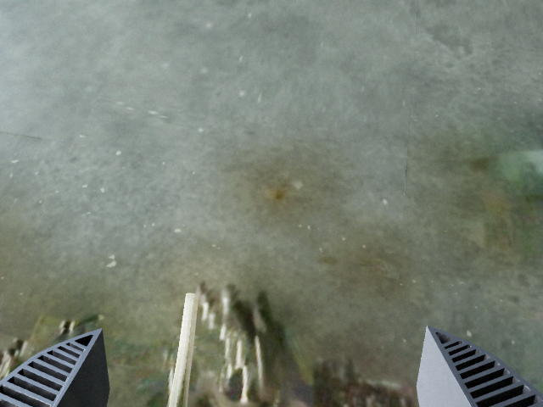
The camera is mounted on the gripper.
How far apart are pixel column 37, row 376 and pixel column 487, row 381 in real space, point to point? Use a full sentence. Pixel column 487, row 381 lies at a distance from pixel column 37, row 376 of about 116 millimeters.
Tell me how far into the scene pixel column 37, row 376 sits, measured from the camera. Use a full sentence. Looking through the camera, pixel column 37, row 376 is about 132 millimeters away.
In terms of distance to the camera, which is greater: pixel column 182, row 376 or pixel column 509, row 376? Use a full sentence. Between pixel column 182, row 376 and pixel column 509, row 376, the more distant from the lens is pixel column 182, row 376.
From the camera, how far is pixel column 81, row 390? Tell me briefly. Pixel column 81, row 390 is at a depth of 135 millimeters.
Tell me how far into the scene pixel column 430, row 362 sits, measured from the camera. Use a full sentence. The camera sees pixel column 430, row 362 at a depth of 146 millimeters.
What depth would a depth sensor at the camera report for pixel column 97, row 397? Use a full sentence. Relative to the camera, pixel column 97, row 397 sits at a depth of 148 millimeters.
